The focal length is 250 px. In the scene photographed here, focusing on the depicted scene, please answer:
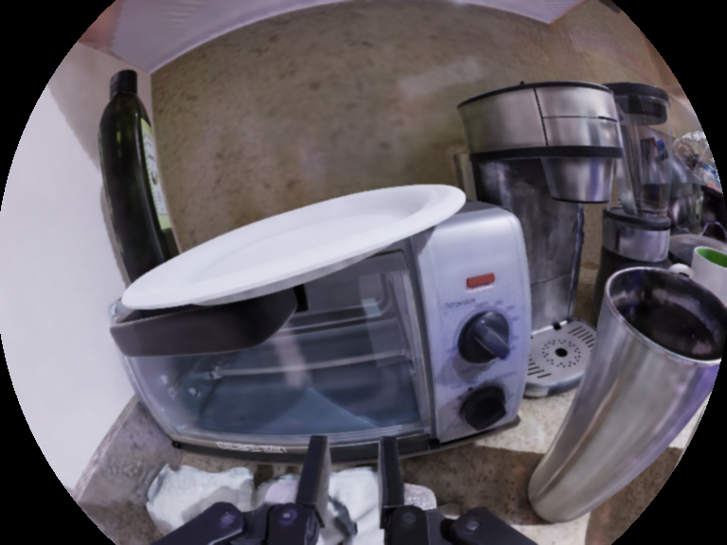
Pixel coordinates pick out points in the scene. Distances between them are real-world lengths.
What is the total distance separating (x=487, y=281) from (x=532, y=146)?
0.419 ft

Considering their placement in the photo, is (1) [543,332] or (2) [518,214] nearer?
(2) [518,214]

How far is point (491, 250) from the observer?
0.470 ft

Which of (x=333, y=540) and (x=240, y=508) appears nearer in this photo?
(x=333, y=540)

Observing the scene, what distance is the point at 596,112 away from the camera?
0.107m

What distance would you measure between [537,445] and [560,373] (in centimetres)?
9.0

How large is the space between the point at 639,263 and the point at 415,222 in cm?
40.2

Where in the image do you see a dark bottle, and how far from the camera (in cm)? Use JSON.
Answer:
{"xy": [124, 171], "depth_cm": 15.7}

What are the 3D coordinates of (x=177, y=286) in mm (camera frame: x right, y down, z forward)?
(-113, 8, 126)

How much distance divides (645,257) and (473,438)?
1.133 feet

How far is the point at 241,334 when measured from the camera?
4.16 inches

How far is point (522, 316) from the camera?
0.146 m

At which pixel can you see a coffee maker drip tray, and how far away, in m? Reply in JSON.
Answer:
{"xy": [557, 335], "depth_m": 0.267}

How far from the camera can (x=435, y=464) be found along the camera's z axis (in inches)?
7.30

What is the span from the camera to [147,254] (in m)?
0.188

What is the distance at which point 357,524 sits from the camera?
120mm

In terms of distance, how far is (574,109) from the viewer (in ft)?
0.382

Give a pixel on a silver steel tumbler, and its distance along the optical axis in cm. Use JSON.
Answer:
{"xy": [646, 304], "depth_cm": 7.8}

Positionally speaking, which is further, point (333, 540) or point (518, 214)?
point (518, 214)

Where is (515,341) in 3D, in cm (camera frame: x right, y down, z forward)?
(10.4, 4.7, 14.9)

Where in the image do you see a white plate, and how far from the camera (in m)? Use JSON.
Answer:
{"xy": [348, 231], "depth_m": 0.165}
